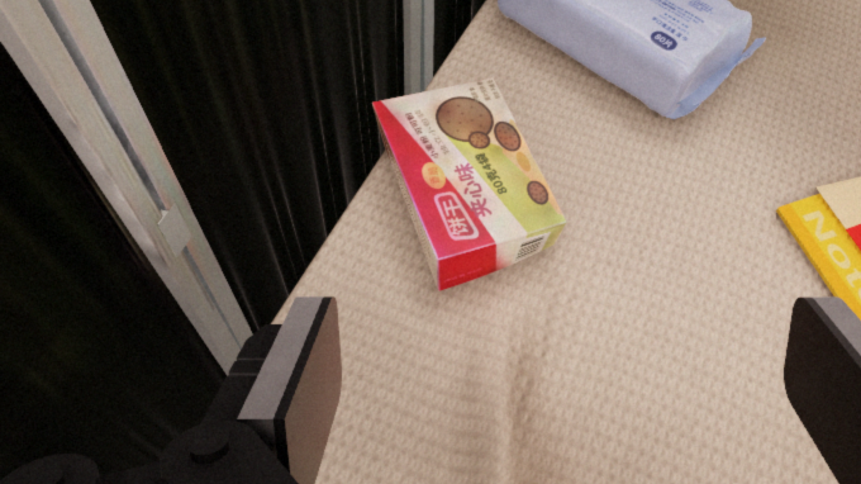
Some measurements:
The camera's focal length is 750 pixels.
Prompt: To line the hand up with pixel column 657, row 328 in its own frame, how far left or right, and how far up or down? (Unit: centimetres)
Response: 11.1 cm to the right, then 21.9 cm down

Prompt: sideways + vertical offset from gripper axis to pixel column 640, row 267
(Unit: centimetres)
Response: 10.4 cm to the right, then 18.9 cm down

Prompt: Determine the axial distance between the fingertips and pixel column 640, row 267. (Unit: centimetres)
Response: About 39.0 cm

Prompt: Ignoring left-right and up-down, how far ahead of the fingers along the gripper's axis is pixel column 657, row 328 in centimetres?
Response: About 35.1 cm

